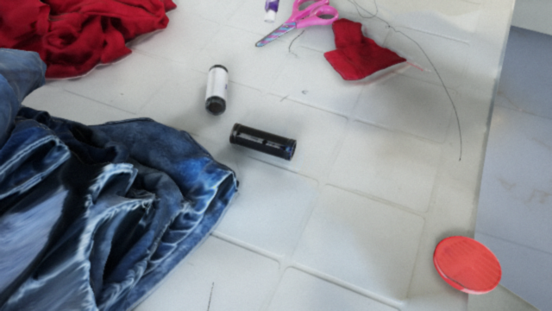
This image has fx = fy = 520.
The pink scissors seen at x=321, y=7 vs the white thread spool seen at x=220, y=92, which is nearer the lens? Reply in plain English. The white thread spool is closest.
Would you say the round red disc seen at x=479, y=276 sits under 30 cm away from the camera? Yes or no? no
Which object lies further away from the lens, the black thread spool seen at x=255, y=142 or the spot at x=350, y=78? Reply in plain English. The spot at x=350, y=78, it's more distant.
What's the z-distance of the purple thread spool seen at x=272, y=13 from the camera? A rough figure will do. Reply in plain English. Depth: 50 cm.
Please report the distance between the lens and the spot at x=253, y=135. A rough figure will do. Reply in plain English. Its depth is about 45 cm.
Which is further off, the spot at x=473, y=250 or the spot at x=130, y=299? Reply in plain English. The spot at x=473, y=250.
